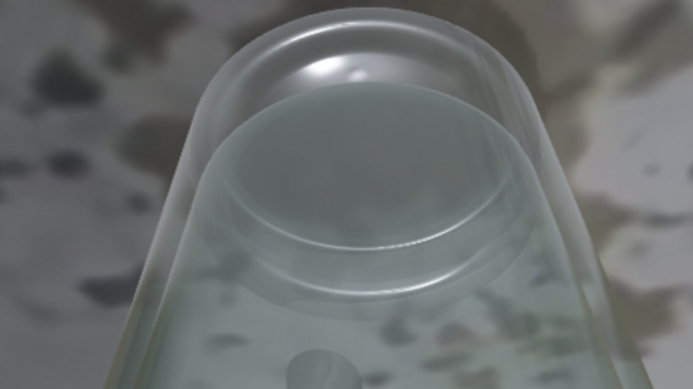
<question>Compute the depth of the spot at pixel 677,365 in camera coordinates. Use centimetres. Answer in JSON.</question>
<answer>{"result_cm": 19.2}</answer>
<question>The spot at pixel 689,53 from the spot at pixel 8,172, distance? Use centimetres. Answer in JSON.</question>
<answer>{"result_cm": 10.9}</answer>
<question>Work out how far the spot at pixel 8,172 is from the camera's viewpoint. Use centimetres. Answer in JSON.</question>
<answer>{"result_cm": 15.0}</answer>
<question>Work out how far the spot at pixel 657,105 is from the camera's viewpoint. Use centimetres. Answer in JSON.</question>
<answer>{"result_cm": 14.1}</answer>
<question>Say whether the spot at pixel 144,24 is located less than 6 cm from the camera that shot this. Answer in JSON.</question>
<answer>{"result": false}</answer>
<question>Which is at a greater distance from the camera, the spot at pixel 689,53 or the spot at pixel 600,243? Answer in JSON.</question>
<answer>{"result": "spot at pixel 600,243"}</answer>
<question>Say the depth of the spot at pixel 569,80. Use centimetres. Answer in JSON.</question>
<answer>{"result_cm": 13.7}</answer>
